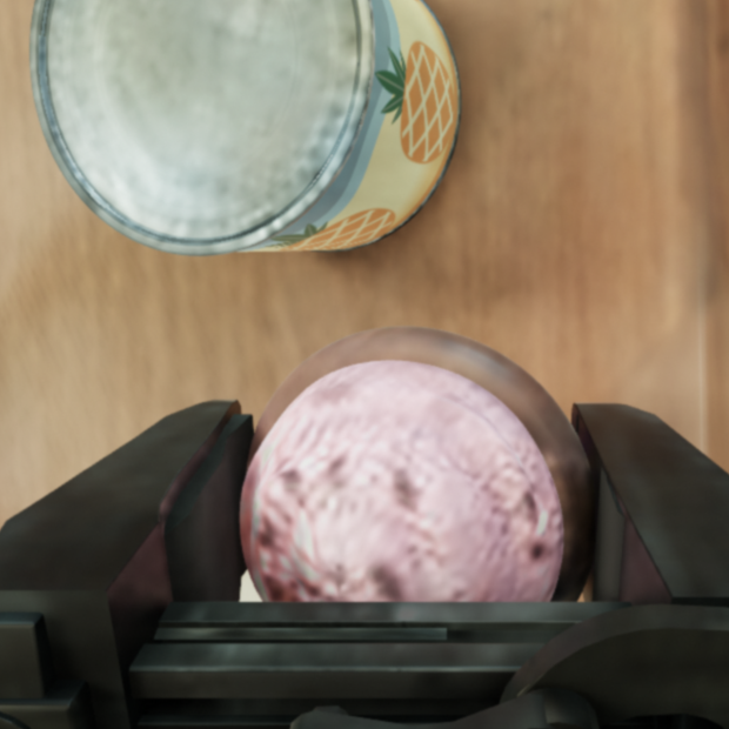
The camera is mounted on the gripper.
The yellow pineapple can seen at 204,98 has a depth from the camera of 12.4 centimetres.
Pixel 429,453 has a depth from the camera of 8.3 centimetres.
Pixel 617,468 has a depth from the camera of 8.6 centimetres.
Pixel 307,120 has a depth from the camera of 11.7 centimetres.
